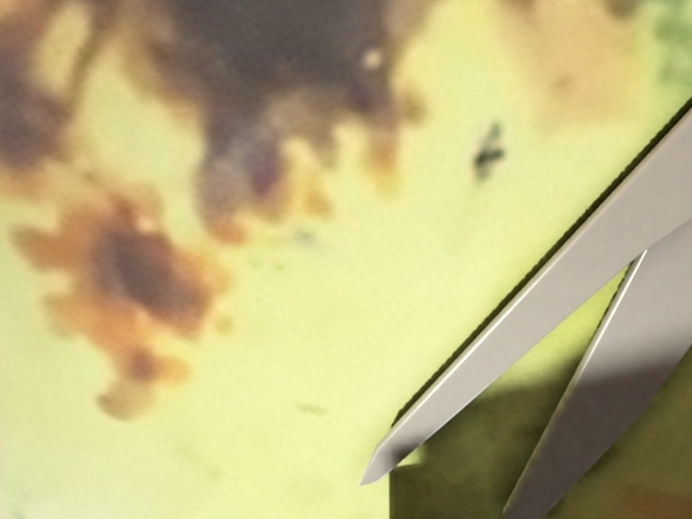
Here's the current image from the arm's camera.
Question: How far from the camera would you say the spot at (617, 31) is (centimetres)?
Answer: 8.7 centimetres from the camera.

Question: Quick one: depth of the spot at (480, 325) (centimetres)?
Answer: 10.8 centimetres.

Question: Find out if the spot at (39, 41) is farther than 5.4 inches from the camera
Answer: no

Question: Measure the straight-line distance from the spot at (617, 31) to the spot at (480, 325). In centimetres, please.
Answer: Around 4.7 centimetres.

